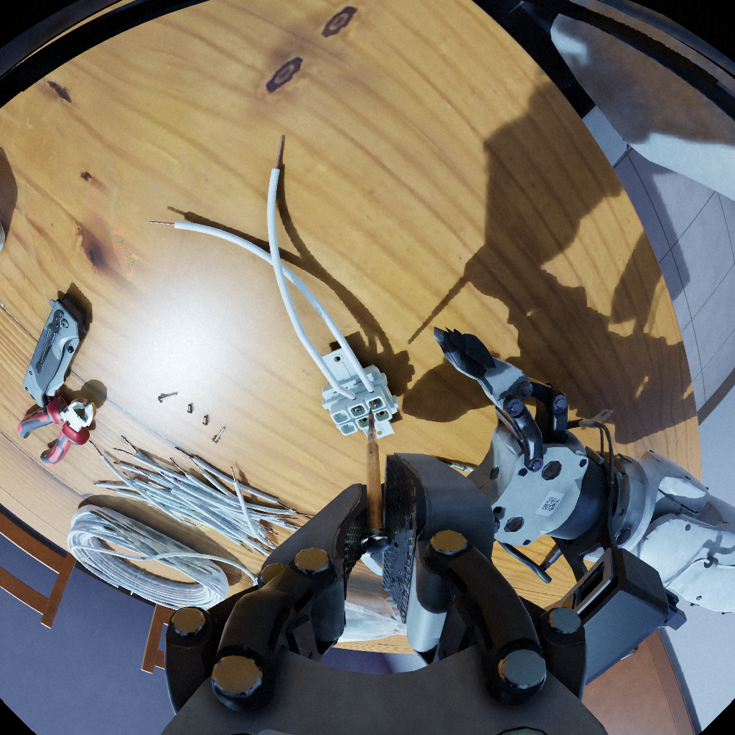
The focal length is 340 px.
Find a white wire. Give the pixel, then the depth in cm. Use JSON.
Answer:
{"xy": [296, 283], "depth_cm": 17.8}

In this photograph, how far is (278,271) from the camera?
0.550 ft

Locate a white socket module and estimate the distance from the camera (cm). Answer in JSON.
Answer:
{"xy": [349, 406], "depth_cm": 20.4}

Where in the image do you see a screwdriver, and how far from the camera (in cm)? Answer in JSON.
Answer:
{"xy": [382, 538], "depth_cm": 9.3}

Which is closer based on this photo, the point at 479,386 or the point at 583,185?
the point at 583,185

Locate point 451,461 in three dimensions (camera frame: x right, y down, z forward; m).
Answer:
(0.072, 0.080, 0.277)

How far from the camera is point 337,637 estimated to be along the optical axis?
0.235 feet

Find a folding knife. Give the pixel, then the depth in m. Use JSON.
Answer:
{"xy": [65, 317], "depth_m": 0.170}

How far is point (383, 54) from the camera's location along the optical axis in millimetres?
124

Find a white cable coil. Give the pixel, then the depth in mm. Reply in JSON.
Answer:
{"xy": [107, 527], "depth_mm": 269}

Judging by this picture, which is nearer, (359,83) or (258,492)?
(359,83)

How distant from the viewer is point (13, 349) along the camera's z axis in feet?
0.624

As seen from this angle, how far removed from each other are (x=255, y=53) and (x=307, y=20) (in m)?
0.033

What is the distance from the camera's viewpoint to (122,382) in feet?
0.710

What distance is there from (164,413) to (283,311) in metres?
0.134

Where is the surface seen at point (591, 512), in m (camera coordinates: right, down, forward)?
(0.133, 0.086, 0.159)

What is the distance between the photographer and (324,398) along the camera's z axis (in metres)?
0.220

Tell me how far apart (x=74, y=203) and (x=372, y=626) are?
1.631ft

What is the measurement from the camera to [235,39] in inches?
4.36

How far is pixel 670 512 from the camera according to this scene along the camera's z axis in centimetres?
16.3

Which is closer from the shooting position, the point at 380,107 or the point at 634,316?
the point at 380,107

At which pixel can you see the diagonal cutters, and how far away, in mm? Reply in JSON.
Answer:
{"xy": [44, 417], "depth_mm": 209}

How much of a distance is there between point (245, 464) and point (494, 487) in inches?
7.72
